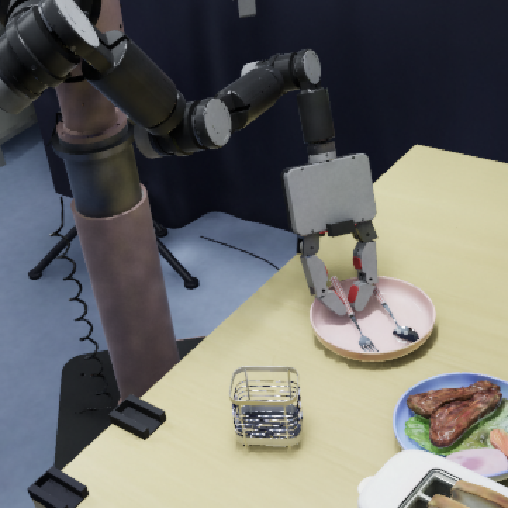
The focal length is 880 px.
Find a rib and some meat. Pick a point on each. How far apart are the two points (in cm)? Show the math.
Rib: pixel (439, 398), depth ≈ 132.3 cm
Meat: pixel (472, 410), depth ≈ 128.7 cm
Difference in the image plane ≈ 3.8 cm
Depth difference = 132.3 - 128.7 = 3.6 cm
Total distance = √(difference in the image plane² + depth difference²) = √(3.8² + 3.6²) = 5.2 cm
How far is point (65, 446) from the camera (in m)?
2.098
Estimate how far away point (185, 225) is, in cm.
321.2
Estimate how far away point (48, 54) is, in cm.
113.8
